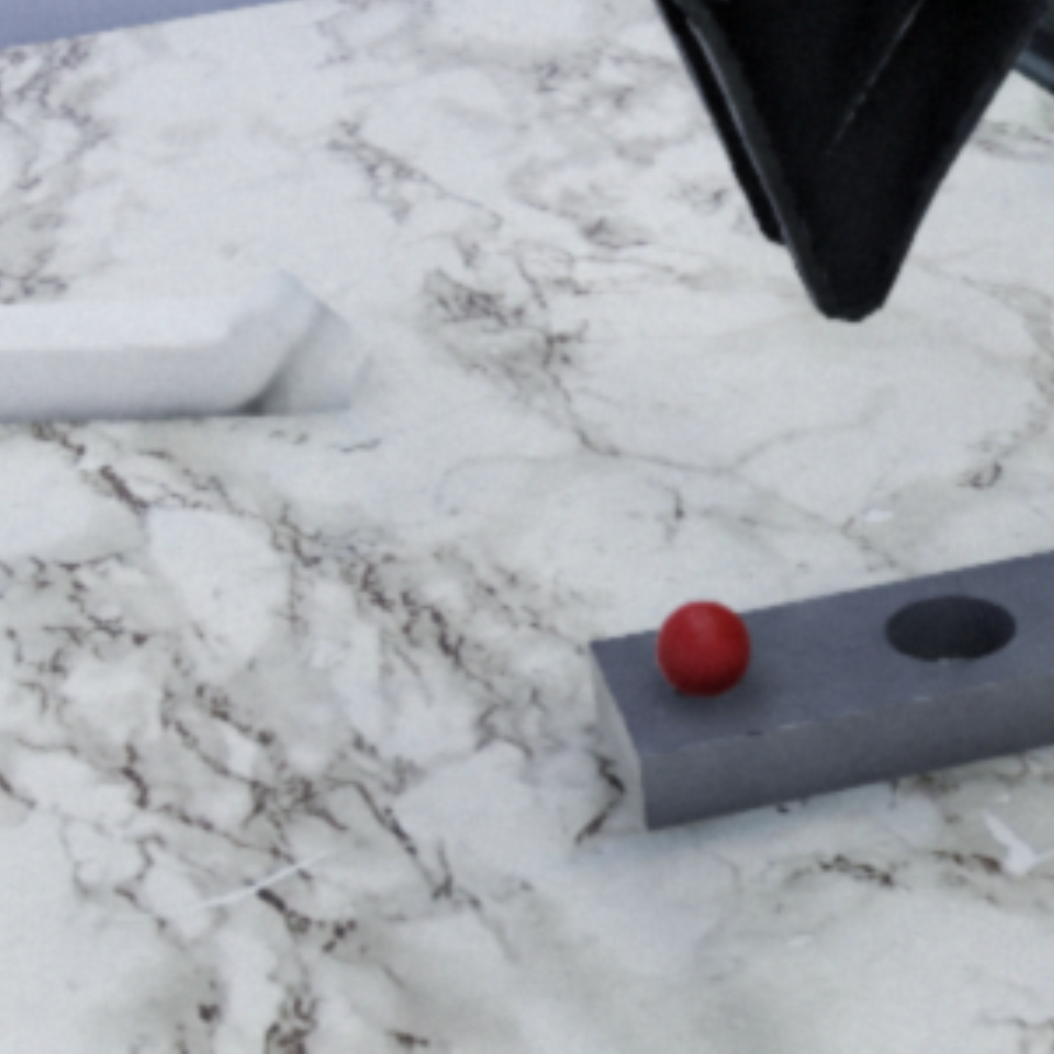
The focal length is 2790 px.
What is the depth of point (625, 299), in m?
0.739
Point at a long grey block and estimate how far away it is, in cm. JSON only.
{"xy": [1027, 632], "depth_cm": 52.6}
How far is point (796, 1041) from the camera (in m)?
0.445
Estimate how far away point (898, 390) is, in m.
0.671
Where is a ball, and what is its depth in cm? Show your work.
Location: (712, 656)
Opposite edges: (654, 647), (751, 647)
Size in the image = 751 - 654 = 97 px
Actual size ≈ 1.8 cm
Depth = focal length × actual size / size in the image = 2790 × 1.8 / 97 = 51.8 cm
